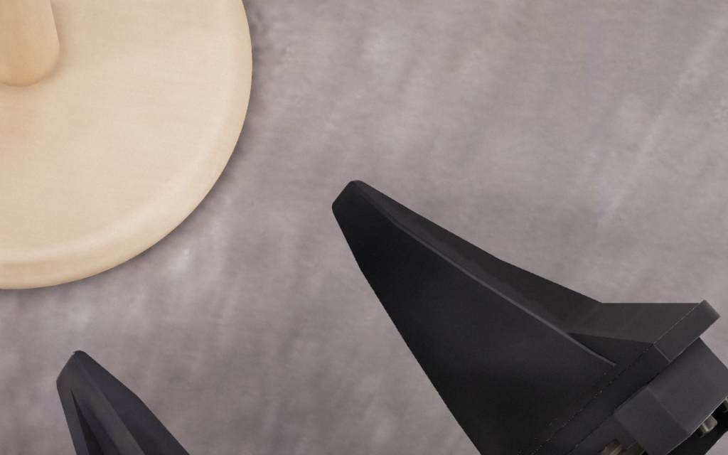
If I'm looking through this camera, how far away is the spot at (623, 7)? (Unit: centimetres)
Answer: 59.2 cm
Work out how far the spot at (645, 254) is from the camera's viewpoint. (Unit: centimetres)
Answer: 56.8 cm
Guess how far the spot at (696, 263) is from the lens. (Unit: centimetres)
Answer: 56.9 cm
